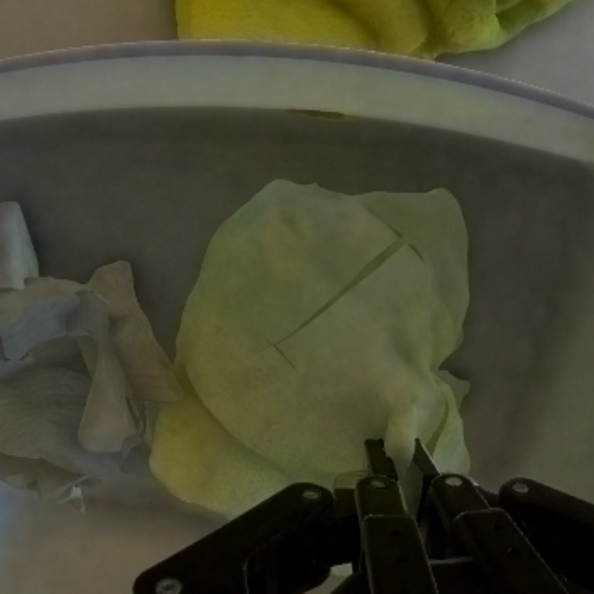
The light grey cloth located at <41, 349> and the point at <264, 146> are 5.6 inches apart.
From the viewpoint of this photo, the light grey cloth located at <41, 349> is 7.9 inches away.
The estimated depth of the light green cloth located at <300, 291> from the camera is 6.1 inches.
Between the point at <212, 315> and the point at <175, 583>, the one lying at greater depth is the point at <212, 315>.
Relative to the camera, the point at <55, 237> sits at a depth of 9.5 inches.
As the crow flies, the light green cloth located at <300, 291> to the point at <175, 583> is 3.9 inches.
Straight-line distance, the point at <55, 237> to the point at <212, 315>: 5.0 inches.
